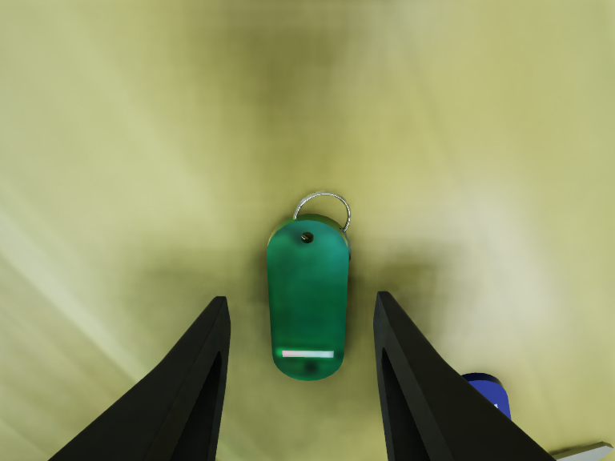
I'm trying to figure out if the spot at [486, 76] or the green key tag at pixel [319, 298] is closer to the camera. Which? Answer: The spot at [486, 76], it seems.
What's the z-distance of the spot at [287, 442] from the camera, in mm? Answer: Depth: 165 mm.
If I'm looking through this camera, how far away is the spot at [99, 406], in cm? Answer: Depth: 15.6 cm.
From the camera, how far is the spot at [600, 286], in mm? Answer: 127 mm or so.
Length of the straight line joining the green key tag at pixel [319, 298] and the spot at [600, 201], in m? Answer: About 0.080 m apart.
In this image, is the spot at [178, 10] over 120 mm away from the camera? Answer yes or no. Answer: No
